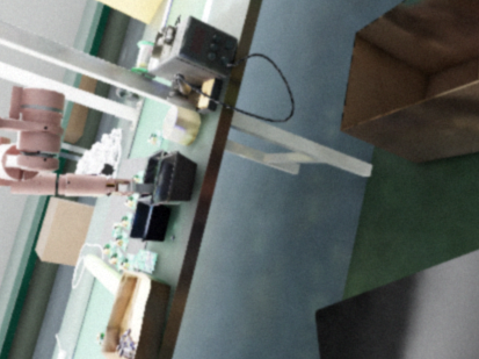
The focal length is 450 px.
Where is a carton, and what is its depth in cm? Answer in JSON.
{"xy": [420, 88], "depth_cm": 138.9}
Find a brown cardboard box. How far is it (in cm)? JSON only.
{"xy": [138, 289], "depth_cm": 108.2}
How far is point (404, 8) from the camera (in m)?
1.131
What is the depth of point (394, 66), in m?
1.330
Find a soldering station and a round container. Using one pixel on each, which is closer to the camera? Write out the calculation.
Soldering station: pixel (181, 49), depth: about 91.0 cm
Round container: pixel (179, 119), depth: about 101.4 cm
Compare the depths: 91.0 < 101.4
Answer: soldering station
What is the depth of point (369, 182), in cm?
151.5
